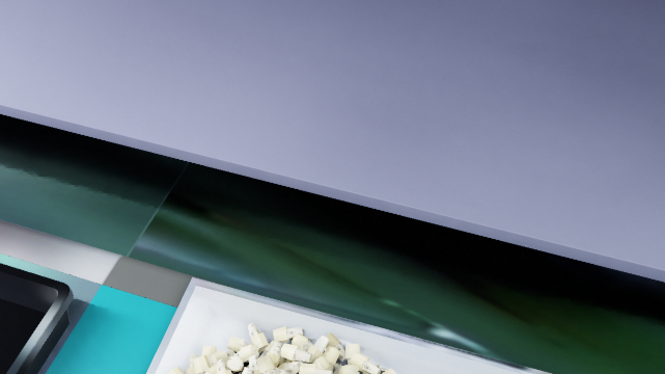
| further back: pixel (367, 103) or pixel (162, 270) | Pixel (162, 270). |
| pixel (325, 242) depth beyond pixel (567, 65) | 29.5 centimeters. |
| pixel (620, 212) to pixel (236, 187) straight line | 65.7 centimeters. |
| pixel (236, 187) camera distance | 108.9 centimeters. |
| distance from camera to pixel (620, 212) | 59.0 centimeters. |
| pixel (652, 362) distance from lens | 87.9 centimeters. |
